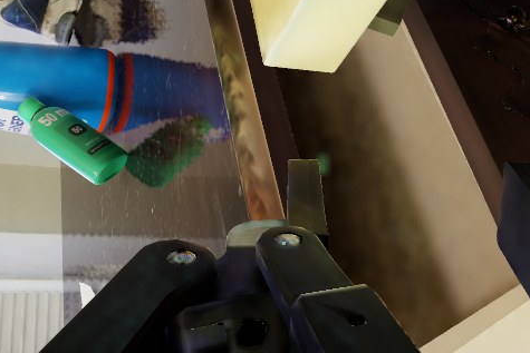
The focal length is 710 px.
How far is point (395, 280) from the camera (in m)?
0.423
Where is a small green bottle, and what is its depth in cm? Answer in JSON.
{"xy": [56, 131], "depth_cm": 56.3}
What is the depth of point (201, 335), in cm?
11.9
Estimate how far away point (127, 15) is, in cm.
62.5
